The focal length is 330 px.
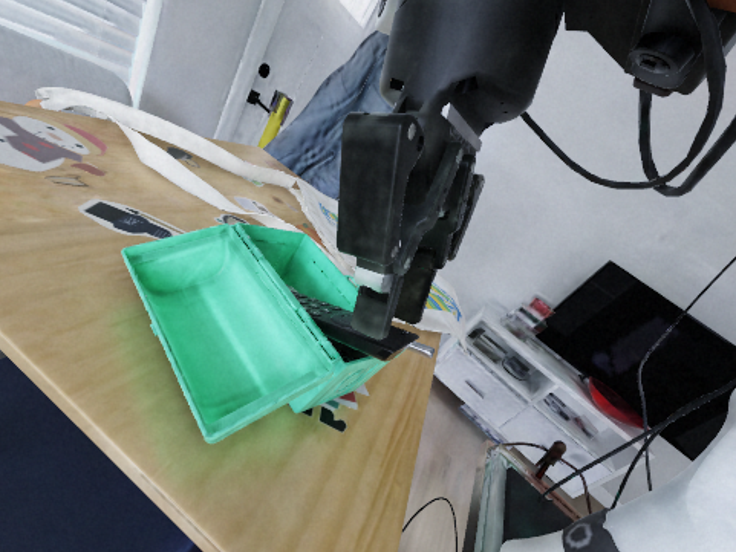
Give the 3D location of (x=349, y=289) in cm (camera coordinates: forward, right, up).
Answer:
(27.1, -2.0, -1.3)

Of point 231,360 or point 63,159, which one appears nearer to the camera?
point 231,360

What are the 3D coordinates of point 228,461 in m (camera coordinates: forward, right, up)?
(0.155, -0.074, -0.097)

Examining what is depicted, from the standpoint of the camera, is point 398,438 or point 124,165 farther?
point 124,165

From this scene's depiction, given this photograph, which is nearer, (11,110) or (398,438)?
(398,438)

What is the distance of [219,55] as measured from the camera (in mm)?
1505

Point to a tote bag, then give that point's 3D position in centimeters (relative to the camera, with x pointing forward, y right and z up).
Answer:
[147,155], at (35.2, -25.4, 13.5)

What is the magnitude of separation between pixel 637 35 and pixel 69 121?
1.558ft

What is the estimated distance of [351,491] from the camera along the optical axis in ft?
0.611

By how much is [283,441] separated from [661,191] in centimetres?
28.2

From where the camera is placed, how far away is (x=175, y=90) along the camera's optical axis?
4.669 ft

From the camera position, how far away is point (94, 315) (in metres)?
0.172

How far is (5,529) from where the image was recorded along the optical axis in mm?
369

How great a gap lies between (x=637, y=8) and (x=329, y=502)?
10.56 inches

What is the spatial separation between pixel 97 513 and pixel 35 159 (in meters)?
0.548

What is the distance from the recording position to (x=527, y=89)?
0.164 m

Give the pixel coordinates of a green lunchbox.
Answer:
[233, 306]

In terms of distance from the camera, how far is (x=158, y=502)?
12.9 centimetres

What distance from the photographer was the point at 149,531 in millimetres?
470
